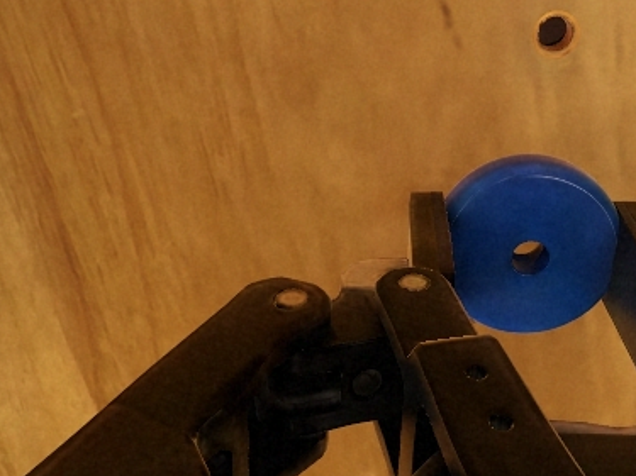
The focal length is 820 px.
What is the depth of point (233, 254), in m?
0.221
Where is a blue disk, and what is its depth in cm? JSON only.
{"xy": [569, 227], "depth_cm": 16.1}
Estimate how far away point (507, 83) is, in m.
0.203
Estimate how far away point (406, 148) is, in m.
0.209
